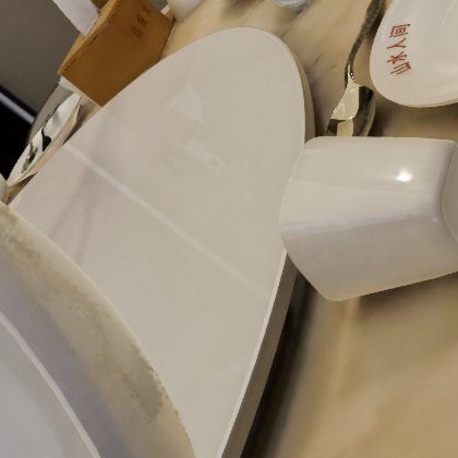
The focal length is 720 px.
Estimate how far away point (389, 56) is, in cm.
42.3
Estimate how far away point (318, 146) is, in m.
0.31
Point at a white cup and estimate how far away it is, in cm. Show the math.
Position in the image: (384, 229)
Edge pixels: (383, 137), (383, 289)
Size in pixels = 289 - 137 = 152 px
True size ≈ 6.4 cm
Depth = focal length · true size / size in pixels = 720 · 6.4 / 152 = 30.3 cm
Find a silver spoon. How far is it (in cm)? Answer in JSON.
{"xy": [362, 108], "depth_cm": 44.4}
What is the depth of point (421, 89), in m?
0.37
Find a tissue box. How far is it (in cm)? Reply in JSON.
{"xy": [104, 21], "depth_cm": 95.5}
